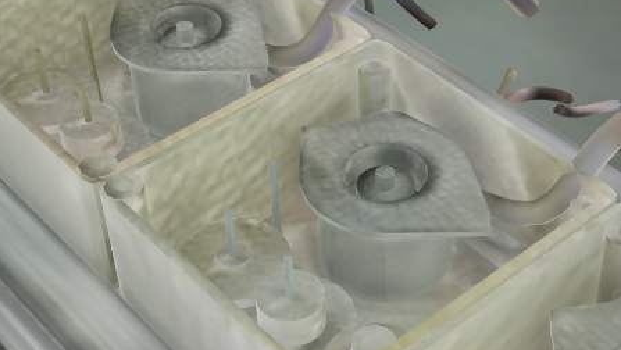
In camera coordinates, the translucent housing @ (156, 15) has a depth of 21.3 centimeters.
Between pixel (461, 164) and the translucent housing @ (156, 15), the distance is 6.3 centimeters.
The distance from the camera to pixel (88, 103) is 19.4 centimeters.
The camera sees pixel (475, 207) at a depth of 17.5 centimeters.
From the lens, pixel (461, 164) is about 18.1 centimeters away.
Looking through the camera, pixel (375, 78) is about 19.4 centimeters away.
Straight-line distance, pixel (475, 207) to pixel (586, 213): 1.7 centimeters.
